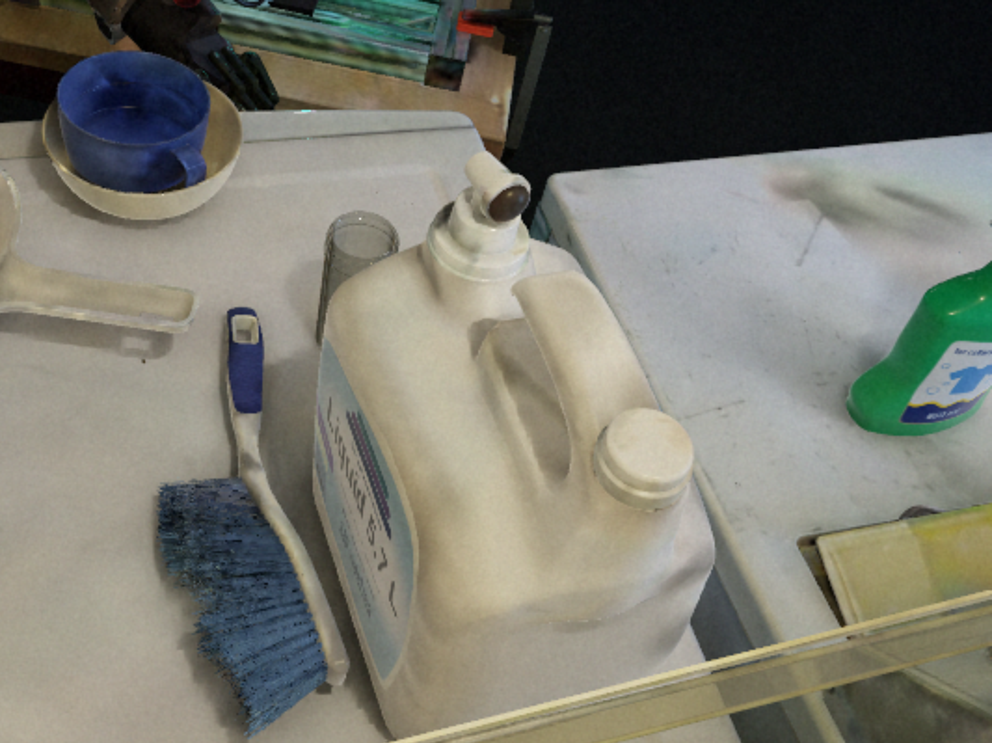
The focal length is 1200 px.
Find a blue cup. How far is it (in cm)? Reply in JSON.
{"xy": [103, 105], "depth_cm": 90.7}
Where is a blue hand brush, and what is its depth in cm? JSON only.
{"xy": [239, 516], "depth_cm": 69.7}
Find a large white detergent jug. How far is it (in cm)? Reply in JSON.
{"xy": [484, 332], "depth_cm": 59.5}
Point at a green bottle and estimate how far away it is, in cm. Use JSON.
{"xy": [951, 341], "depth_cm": 87.0}
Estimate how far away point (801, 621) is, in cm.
83.1
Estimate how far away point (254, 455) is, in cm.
73.5
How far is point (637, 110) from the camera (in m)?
2.72
